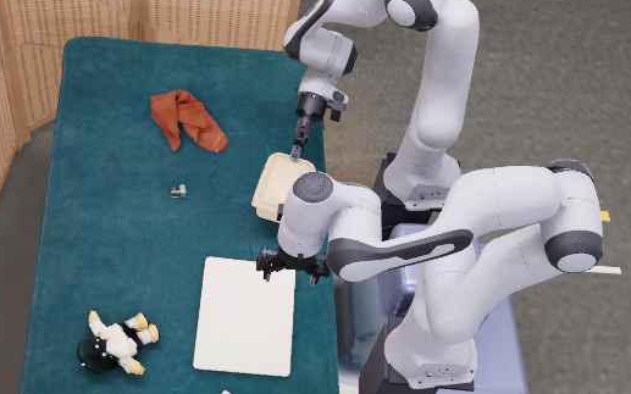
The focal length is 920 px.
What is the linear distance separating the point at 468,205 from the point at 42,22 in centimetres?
179.6

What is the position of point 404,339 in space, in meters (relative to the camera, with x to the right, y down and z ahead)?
(0.200, 0.321, 2.062)

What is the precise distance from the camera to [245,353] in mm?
2105

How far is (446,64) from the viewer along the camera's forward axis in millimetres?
2012

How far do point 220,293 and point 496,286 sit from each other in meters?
0.700

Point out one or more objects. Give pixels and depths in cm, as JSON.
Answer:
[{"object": "white board", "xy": [230, 314], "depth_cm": 215.5}, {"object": "reddish brown cloth", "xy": [186, 115], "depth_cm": 244.6}]

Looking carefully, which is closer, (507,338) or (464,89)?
(464,89)

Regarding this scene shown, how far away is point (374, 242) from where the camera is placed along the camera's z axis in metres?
1.607

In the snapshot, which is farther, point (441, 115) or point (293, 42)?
point (293, 42)

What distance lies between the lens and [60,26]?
116.49 inches

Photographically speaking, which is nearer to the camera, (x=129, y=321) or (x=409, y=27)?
(x=409, y=27)

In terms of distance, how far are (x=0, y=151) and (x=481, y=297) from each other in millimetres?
1832

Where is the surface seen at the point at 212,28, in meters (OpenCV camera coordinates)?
(-0.359, -0.591, 3.254)

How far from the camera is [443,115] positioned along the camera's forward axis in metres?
2.087

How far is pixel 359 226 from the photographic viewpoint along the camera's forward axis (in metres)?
1.622

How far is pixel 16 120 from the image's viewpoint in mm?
3102

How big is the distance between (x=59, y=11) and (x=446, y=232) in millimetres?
1792

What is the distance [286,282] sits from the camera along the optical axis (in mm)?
2225
